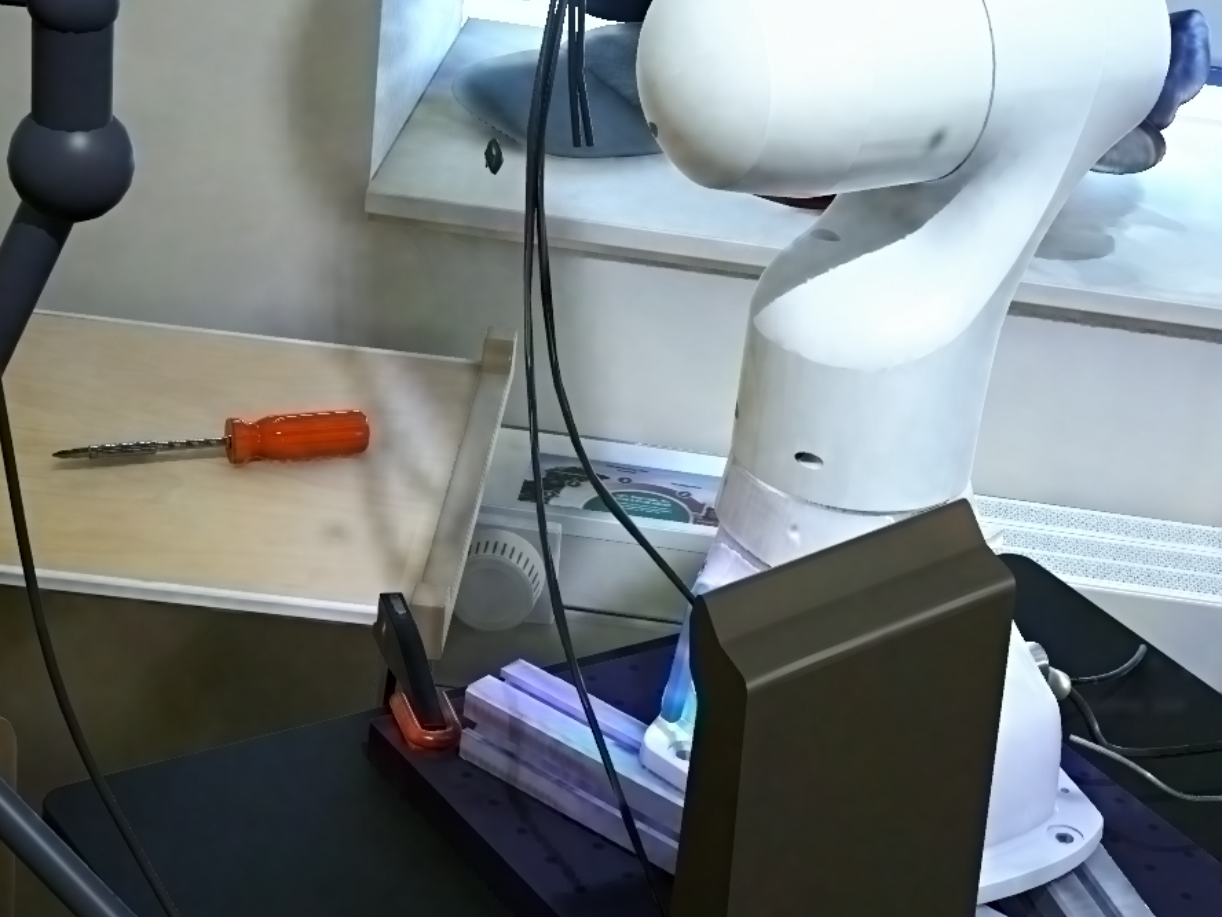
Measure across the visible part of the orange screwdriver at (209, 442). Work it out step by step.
Physical size ≈ 19.0 cm
Edge pixels: (52, 454), (370, 430)
Apparent size = √((370 − 52)² + (454 − 430)²) = 319 px
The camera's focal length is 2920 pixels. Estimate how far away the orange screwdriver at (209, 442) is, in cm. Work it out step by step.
Distance = focal length × physical size ÷ apparent size = 2920 × 19.0 ÷ 319 = 173.9 cm
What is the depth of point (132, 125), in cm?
200.8
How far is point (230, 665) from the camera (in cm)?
216.5
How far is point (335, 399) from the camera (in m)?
1.88
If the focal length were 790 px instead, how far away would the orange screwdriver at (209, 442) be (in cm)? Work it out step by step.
Distance = focal length × physical size ÷ apparent size = 790 × 19.0 ÷ 319 = 47.1 cm
